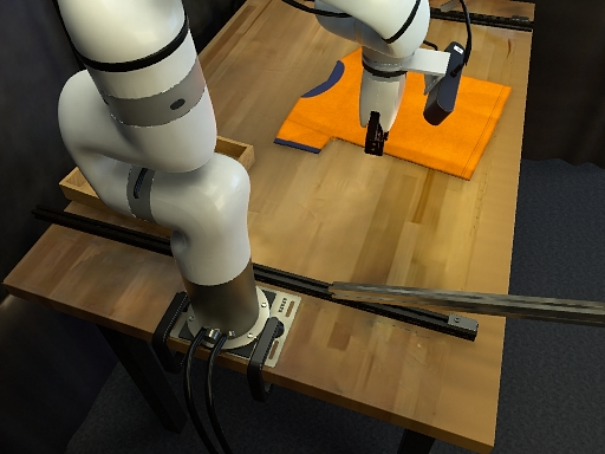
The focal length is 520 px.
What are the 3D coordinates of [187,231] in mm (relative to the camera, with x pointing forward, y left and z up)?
(565, 126, -5)

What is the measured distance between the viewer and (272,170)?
1.000 m

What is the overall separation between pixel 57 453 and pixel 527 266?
62.20 inches

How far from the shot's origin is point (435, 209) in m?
0.921

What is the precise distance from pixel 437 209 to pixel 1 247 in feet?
2.866

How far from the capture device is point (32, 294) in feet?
2.748

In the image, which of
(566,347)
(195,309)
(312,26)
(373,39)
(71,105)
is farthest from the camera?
(566,347)

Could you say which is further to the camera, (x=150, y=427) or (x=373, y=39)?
(x=150, y=427)

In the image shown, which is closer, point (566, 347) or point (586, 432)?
point (586, 432)

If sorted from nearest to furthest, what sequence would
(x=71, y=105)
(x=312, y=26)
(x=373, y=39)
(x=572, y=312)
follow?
(x=71, y=105) < (x=572, y=312) < (x=373, y=39) < (x=312, y=26)

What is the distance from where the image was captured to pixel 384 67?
0.747 metres

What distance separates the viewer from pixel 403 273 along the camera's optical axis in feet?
2.733

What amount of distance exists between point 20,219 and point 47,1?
1.463 ft

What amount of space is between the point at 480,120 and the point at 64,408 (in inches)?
50.12

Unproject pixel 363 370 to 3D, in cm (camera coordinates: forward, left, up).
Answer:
(72.8, -8.6, -20.2)

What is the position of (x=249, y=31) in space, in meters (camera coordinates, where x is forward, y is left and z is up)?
(1.345, 0.137, 0.509)

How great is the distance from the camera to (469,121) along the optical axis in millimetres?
1070

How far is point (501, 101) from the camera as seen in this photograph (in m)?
1.111

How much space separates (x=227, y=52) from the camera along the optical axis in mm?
1282

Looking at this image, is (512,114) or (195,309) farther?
(512,114)

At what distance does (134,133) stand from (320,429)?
122.5 centimetres

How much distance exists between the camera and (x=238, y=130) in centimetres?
108.2

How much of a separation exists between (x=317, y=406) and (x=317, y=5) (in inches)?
46.17
